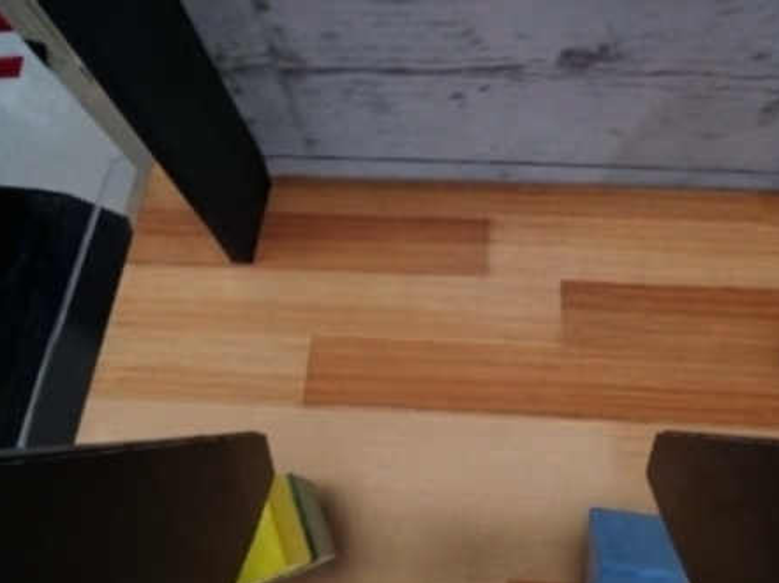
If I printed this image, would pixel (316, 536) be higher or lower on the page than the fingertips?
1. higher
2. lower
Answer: 2
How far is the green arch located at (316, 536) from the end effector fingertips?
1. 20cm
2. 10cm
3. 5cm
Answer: 2
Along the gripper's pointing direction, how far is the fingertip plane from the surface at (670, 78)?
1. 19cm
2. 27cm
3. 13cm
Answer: 3
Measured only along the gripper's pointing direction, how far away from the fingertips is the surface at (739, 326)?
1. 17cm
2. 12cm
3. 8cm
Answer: 2
